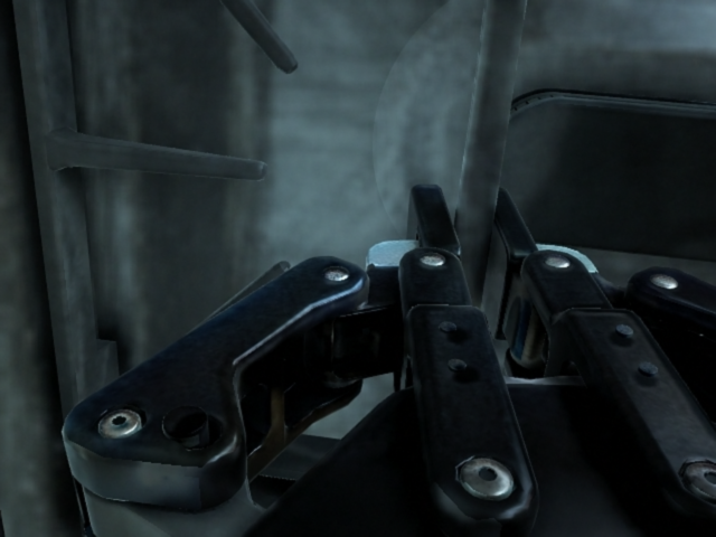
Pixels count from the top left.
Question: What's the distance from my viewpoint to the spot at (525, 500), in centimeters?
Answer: 7.2 cm

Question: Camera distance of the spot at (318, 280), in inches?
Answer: 4.6 in

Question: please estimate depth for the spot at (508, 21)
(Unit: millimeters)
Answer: 126 mm

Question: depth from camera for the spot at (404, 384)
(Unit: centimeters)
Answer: 10.8 cm

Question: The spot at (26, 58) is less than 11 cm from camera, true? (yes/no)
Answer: no

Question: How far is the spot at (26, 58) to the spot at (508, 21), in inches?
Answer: 5.1 in

